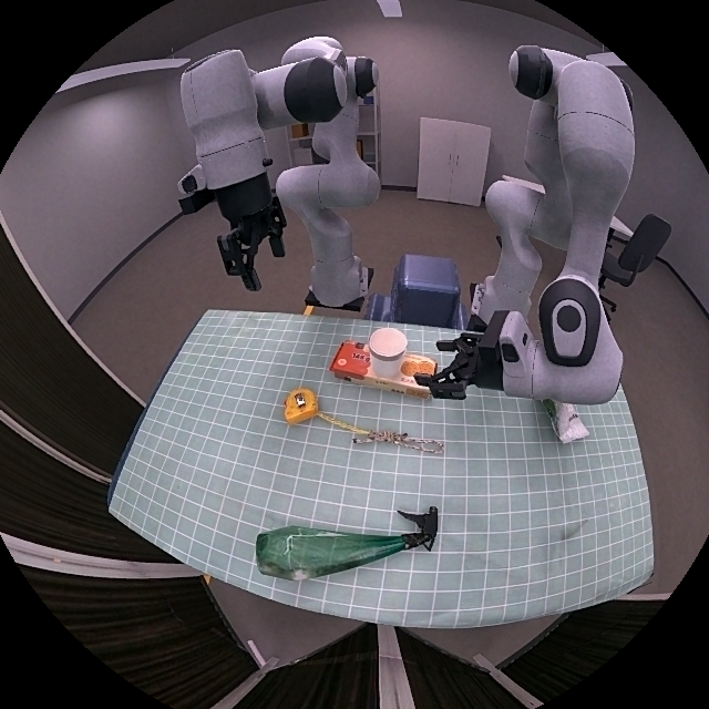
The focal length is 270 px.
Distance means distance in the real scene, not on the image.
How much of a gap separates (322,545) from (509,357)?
386 millimetres

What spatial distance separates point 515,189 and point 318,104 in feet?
1.49

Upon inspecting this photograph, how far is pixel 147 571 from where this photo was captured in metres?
0.50

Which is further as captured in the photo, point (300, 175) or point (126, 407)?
point (126, 407)

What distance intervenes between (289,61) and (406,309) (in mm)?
778

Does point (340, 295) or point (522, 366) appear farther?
point (340, 295)

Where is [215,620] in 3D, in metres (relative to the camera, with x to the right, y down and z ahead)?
(-0.515, 0.986, 0.572)

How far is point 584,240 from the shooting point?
28.4 cm

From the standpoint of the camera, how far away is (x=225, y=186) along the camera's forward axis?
10.10 inches

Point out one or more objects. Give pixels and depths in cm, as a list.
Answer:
- green spray bottle (314,552): 33.2 cm
- white snack bag (569,424): 46.9 cm
- yellow tape measure (305,404): 55.8 cm

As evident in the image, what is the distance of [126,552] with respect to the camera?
0.49 metres

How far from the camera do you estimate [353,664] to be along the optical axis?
1.205 feet

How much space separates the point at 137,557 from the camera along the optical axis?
1.696ft

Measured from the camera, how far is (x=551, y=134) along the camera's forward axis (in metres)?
0.29

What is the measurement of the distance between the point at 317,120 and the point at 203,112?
145 mm

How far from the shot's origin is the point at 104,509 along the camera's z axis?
57.9cm

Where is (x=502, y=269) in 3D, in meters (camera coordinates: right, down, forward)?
(0.369, -0.211, 0.594)

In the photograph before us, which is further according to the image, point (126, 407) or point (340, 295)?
point (126, 407)
